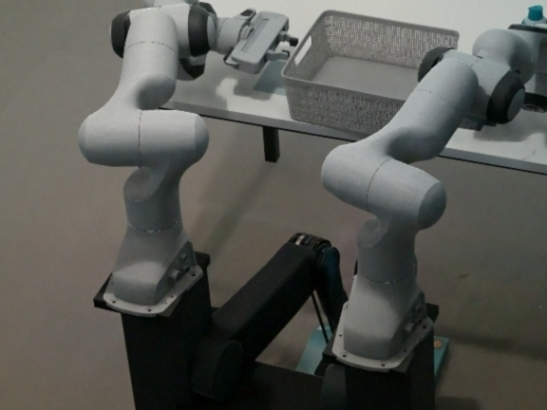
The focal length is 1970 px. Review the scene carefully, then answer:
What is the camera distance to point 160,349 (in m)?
4.128

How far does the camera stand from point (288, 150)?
18.444ft

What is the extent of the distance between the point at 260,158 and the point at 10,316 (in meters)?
0.903

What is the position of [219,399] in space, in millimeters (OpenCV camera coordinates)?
(-114, 412, 4179)

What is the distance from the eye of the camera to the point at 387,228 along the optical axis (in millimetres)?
3670

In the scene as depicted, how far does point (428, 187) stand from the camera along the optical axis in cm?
361.4

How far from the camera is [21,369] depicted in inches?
196.23

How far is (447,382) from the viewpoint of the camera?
15.921 feet

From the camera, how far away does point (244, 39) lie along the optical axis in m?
4.504

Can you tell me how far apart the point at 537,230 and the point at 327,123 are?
41.97 inches

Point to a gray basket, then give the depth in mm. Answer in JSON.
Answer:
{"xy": [331, 93], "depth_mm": 4348}

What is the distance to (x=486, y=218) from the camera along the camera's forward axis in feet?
17.485

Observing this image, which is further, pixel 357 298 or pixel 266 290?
pixel 266 290

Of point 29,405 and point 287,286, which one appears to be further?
point 29,405

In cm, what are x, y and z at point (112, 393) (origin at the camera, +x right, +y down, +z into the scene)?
(-40.1, 46.9, 489.6)

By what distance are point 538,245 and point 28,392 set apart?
4.600 feet

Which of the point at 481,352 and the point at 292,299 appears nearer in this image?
the point at 292,299

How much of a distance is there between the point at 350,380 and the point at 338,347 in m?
0.143
